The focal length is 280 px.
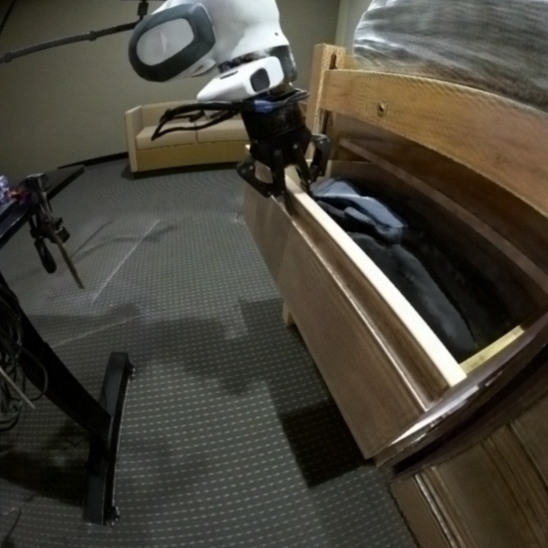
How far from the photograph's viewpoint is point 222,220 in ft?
6.019

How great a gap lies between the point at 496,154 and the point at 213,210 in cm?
187.2

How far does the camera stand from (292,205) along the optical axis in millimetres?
388

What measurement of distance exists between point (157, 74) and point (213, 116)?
12.1cm

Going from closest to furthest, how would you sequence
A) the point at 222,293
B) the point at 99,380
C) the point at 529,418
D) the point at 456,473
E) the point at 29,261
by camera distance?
the point at 529,418 < the point at 456,473 < the point at 99,380 < the point at 222,293 < the point at 29,261

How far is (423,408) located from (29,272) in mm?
2028

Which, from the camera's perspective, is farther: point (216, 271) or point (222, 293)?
point (216, 271)

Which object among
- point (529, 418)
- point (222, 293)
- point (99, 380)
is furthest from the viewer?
point (222, 293)

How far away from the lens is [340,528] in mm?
540

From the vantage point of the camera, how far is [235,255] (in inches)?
60.04

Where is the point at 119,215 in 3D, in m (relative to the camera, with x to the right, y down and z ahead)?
(-1.167, -0.448, 1.867)

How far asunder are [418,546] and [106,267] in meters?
1.858

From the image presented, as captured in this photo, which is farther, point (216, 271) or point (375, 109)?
point (216, 271)

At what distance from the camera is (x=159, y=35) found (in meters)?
0.201

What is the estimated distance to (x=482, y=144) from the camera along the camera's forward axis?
25.1cm

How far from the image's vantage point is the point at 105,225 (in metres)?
1.751

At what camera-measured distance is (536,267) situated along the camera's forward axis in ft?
0.831

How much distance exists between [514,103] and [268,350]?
40.70 inches

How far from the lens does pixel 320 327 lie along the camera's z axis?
36.4cm

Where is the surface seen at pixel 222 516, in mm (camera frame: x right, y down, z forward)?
(-153, 675, 565)

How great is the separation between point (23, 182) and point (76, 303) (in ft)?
3.441

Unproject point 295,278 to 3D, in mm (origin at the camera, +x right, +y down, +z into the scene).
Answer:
(33, 7, 425)

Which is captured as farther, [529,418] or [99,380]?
[99,380]
